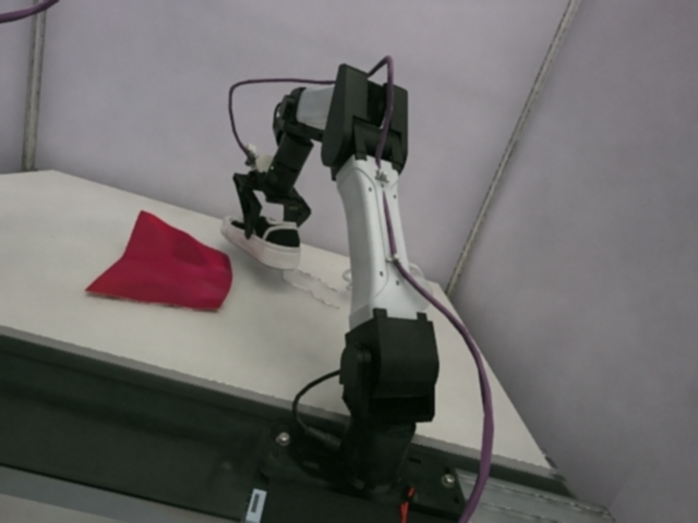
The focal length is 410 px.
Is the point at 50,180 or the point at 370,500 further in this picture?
the point at 50,180

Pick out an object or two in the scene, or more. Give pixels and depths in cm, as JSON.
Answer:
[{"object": "pinkish-red rectangular sheet", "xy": [141, 276], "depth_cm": 63.2}]

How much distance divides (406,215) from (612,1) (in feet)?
2.034

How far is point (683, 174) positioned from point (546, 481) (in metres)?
0.418

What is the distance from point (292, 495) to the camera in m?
0.355

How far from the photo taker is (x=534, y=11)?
0.986m

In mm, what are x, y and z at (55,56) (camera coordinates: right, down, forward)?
(-730, -511, 1012)

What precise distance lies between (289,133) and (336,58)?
0.405 meters

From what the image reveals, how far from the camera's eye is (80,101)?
104.2cm

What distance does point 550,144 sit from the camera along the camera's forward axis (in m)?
0.875

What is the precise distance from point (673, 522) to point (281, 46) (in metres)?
1.107

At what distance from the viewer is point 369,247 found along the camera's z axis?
0.416m

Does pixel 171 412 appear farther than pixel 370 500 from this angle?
Yes

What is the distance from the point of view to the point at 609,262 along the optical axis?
1.934 ft

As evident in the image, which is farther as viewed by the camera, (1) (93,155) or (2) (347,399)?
(1) (93,155)

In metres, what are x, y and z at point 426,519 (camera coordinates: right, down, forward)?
(0.072, 0.237, 0.373)

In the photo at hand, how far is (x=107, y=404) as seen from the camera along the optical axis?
1.304 feet

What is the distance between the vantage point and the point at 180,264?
0.702 m
